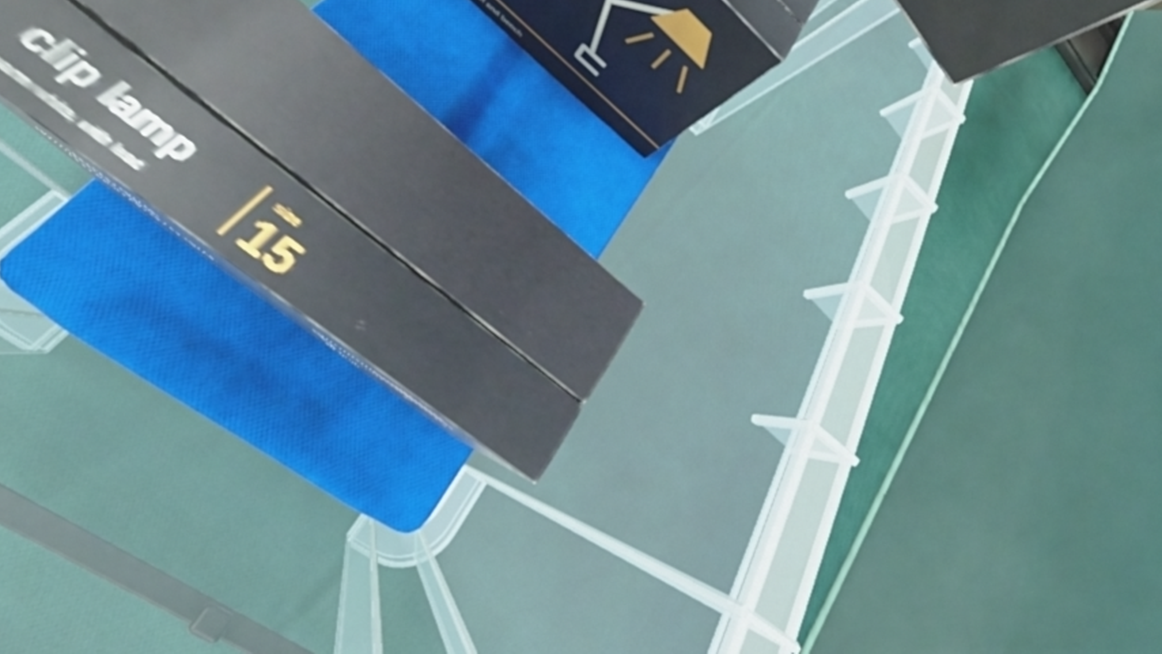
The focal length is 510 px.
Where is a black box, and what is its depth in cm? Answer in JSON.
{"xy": [427, 261], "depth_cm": 11.0}
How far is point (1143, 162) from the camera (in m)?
0.416
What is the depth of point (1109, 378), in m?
0.307
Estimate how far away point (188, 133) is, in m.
0.096
